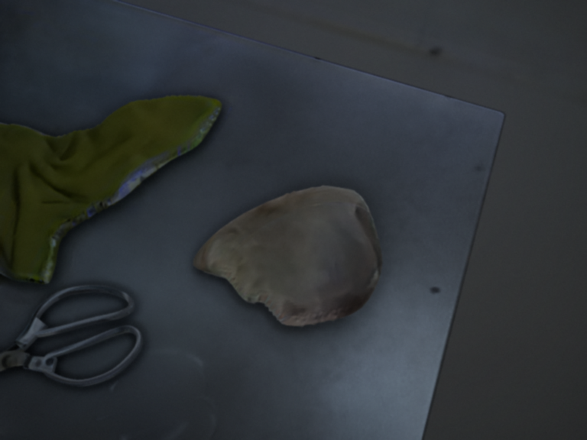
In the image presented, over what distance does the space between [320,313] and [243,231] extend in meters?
0.109

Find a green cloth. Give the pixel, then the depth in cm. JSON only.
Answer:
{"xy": [30, 226], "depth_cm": 79.3}

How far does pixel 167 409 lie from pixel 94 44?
15.51 inches

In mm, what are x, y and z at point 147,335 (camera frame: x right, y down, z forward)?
(-139, 110, 790)

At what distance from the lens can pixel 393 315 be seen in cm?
80.3

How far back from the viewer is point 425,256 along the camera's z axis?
0.823 meters

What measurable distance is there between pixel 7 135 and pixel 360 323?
1.297ft

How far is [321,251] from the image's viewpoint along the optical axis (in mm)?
774

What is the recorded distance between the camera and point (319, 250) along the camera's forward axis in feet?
2.540

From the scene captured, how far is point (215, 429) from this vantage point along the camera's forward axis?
76.4 centimetres

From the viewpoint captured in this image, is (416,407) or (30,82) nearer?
(416,407)

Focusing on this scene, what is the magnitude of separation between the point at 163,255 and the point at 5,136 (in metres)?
0.199

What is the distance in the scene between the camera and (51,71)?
87.9 centimetres

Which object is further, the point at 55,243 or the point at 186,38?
the point at 186,38

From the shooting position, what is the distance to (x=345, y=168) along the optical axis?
85.1 cm

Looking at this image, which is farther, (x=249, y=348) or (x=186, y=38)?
(x=186, y=38)

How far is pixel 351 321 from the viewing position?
0.800 metres

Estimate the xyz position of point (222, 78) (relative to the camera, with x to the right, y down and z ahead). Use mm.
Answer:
(-75, -150, 881)

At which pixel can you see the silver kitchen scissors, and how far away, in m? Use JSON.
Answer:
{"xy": [29, 363], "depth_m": 0.768}
